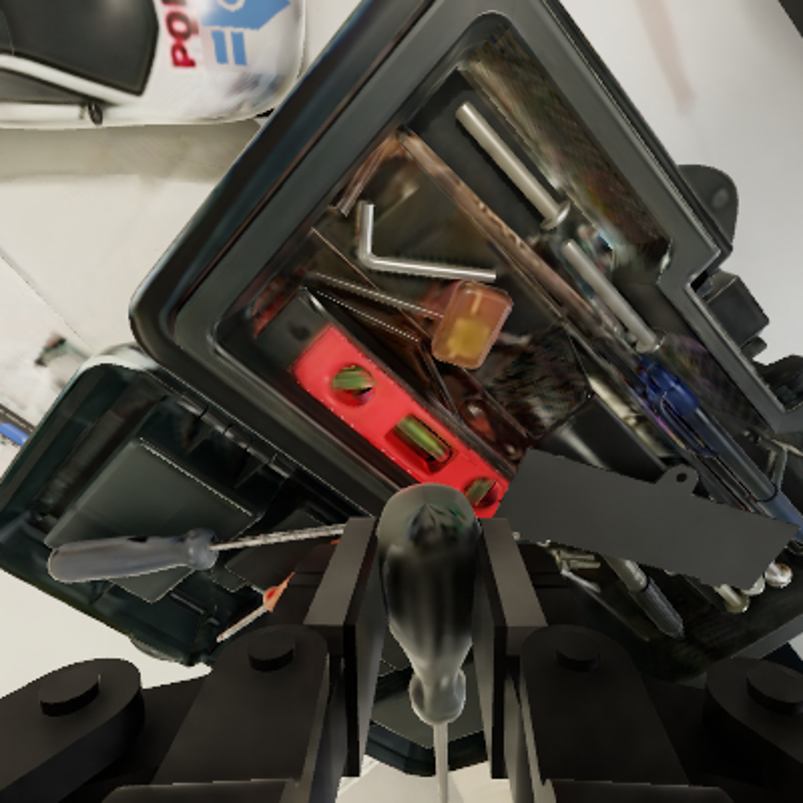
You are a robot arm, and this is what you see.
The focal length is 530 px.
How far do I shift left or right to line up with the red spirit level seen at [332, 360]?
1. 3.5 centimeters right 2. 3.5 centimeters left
2. 3.5 centimeters left
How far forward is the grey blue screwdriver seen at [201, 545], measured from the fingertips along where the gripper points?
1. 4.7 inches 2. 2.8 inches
1. 4.7 inches
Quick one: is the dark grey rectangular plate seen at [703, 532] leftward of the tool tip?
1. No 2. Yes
1. No
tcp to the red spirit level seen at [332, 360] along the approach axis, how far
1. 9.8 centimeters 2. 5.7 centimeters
1. 9.8 centimeters
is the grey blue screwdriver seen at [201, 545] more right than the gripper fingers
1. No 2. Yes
1. No
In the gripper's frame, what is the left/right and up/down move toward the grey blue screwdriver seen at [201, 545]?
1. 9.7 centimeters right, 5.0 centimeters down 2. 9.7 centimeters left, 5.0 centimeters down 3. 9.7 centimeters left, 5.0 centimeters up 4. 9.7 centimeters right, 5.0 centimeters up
2. 9.7 centimeters left, 5.0 centimeters down
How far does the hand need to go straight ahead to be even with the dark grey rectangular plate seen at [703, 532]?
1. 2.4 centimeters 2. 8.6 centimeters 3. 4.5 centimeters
2. 8.6 centimeters
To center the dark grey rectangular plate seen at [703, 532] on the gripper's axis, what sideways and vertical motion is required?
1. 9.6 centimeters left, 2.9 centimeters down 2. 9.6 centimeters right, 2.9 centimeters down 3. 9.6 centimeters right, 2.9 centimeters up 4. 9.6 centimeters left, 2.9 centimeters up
2. 9.6 centimeters right, 2.9 centimeters down
